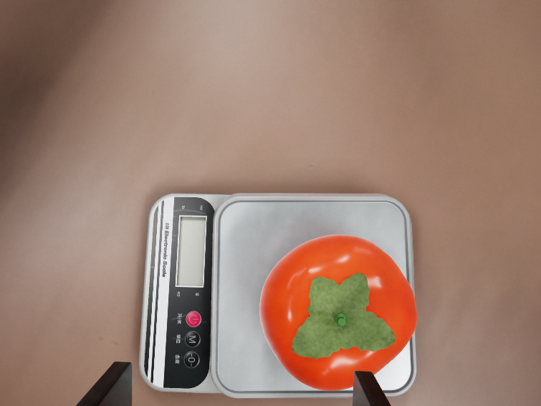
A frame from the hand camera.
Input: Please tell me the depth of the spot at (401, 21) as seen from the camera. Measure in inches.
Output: Around 12.6in
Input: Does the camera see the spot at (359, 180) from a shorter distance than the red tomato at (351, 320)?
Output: No
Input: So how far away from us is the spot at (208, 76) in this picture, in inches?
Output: Around 12.1in
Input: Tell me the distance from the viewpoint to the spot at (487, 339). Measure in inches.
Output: Around 11.3in
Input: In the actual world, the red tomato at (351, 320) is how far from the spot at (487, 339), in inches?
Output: Around 7.0in
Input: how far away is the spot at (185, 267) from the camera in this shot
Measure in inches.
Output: Around 10.3in
